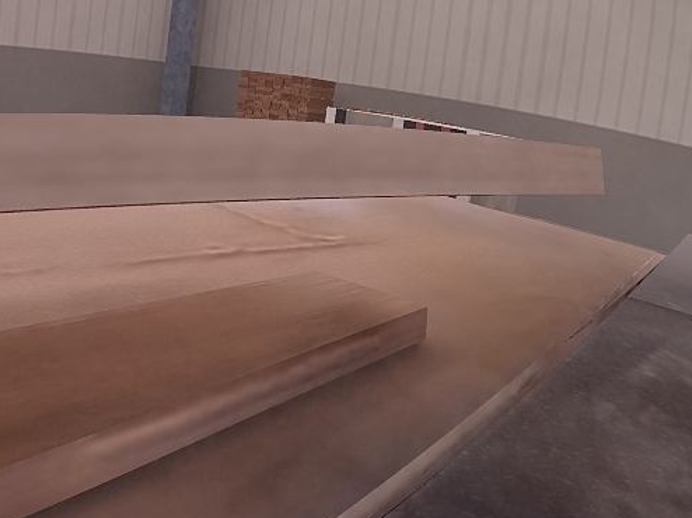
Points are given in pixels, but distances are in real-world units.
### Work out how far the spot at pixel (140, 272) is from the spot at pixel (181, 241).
112 millimeters

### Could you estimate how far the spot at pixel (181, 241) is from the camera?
619 millimeters

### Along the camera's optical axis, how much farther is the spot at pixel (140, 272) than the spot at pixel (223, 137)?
330 millimeters

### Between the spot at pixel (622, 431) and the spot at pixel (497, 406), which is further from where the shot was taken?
the spot at pixel (497, 406)

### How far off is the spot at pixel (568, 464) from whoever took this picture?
311 millimeters

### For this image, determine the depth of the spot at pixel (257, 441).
298 millimeters

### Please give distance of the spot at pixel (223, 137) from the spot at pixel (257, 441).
158 millimeters

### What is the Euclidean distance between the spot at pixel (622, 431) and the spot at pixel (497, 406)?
79 millimeters

